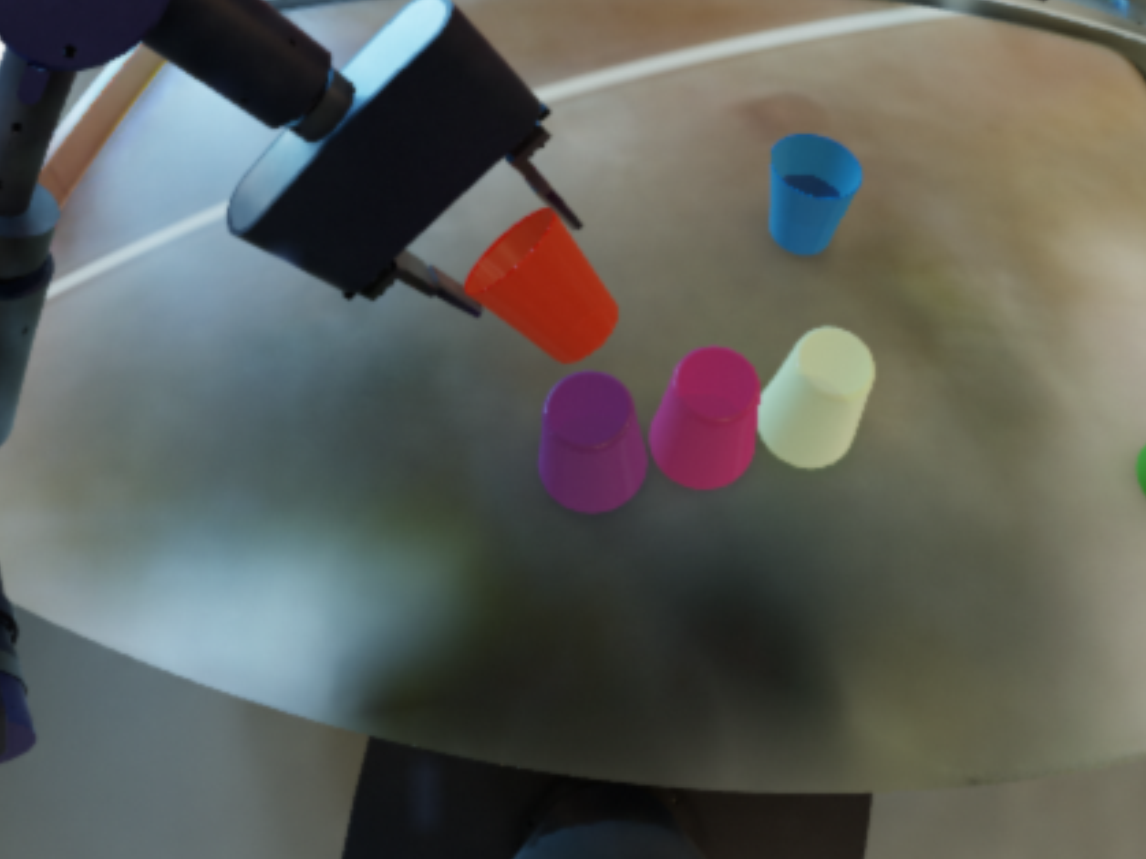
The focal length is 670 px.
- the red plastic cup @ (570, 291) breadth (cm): 6.4
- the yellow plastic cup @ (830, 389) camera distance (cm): 38.0
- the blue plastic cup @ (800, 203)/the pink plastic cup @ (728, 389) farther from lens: blue plastic cup
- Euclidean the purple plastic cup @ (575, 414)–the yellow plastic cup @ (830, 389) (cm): 16.3
